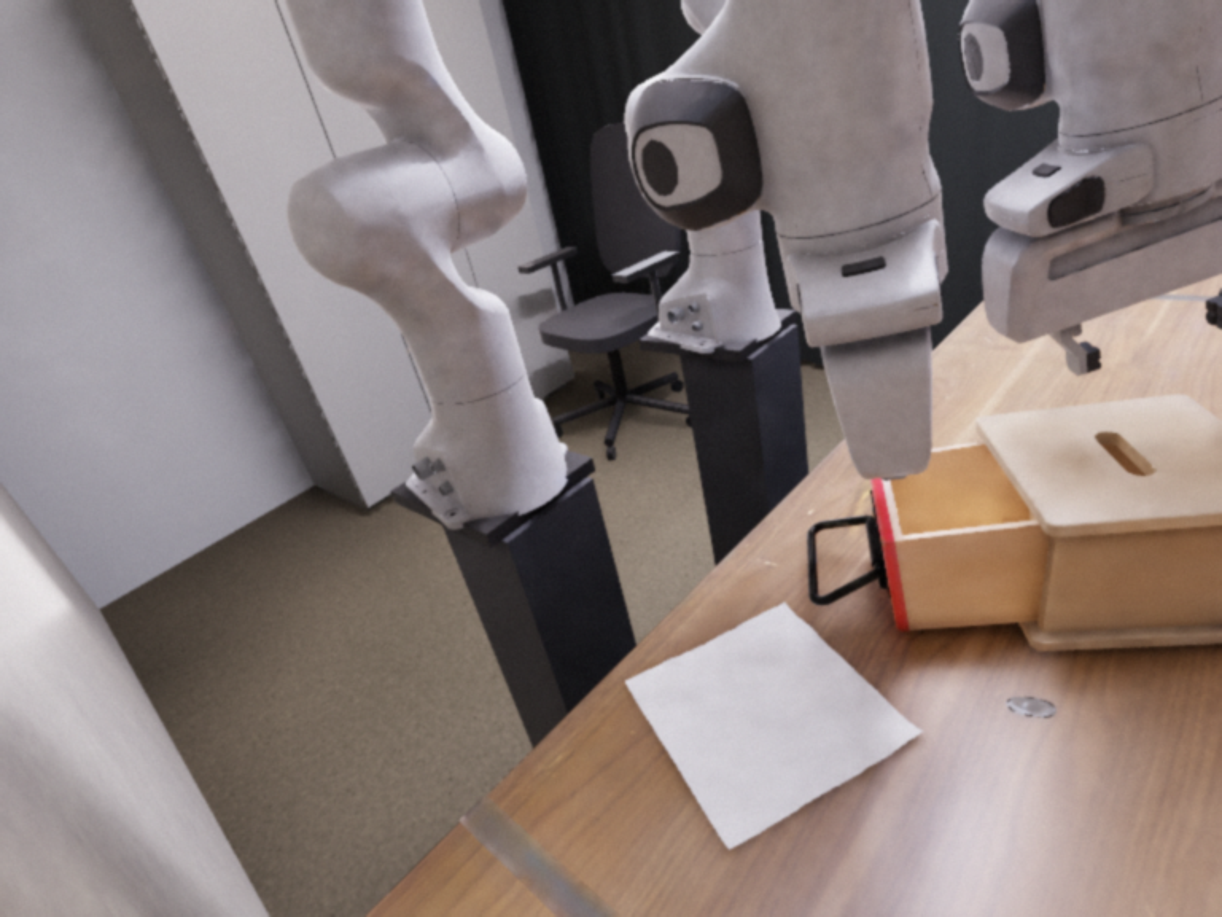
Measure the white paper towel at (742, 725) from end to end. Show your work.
Physical span ≈ 14.9 cm
Edges: (677, 765), (848, 663)
Span in the image = √((848 − 677)² + (765 − 663)²) = 199 px
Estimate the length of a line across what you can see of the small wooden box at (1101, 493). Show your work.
Physical span ≈ 18.7 cm
Edges: (1097, 402), (1108, 647)
Span in the image = √((1108 − 1097)² + (647 − 402)²) = 245 px
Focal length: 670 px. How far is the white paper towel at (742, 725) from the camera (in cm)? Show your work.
Depth = focal length × physical span / span in the image = 670 × 14.9 / 199 = 50.2 cm
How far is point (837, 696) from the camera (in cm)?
48.0
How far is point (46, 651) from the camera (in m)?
1.02
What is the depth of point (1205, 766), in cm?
39.1
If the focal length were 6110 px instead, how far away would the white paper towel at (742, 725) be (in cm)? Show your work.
Depth = focal length × physical span / span in the image = 6110 × 14.9 / 199 = 457.5 cm
